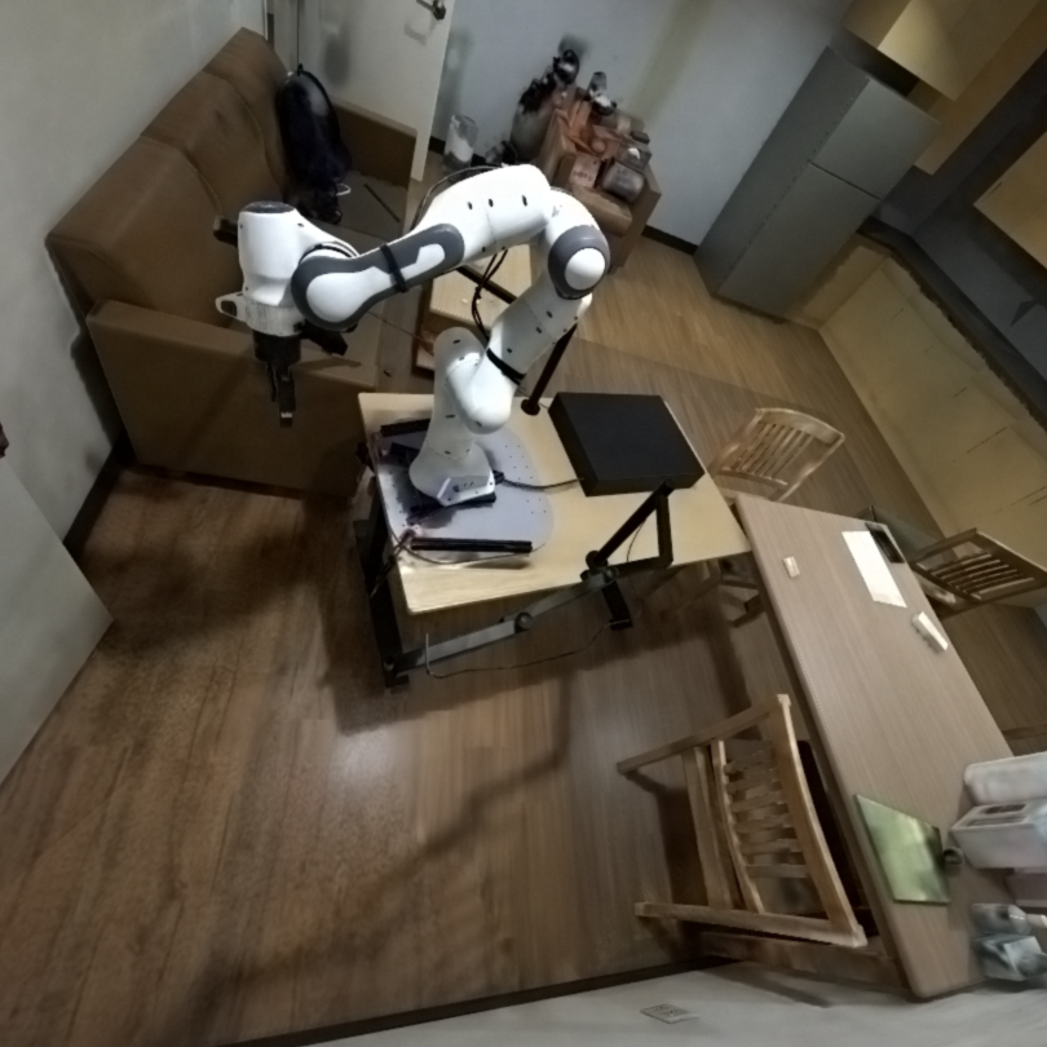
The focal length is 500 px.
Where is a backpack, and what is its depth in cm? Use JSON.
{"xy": [312, 157], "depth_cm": 221.2}
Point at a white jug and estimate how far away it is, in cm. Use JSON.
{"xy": [1026, 842], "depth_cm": 116.8}
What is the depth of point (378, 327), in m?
2.04
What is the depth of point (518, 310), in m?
0.94
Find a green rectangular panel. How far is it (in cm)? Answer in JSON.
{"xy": [909, 879], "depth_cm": 116.9}
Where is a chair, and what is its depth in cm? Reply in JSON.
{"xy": [785, 874], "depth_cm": 114.4}
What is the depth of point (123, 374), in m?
1.42
